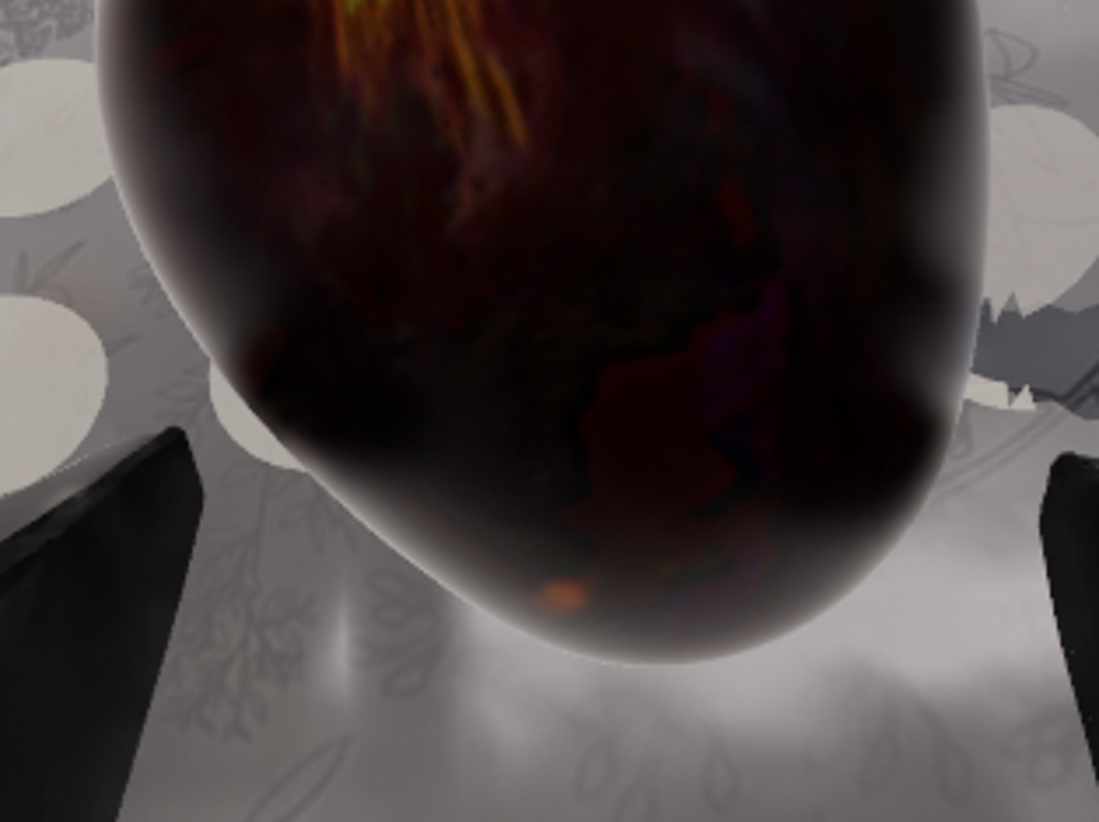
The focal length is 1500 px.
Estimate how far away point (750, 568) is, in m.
0.12
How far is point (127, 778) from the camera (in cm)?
13.8
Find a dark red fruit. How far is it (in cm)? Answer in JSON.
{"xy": [614, 61], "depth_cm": 9.6}
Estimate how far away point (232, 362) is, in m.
0.12
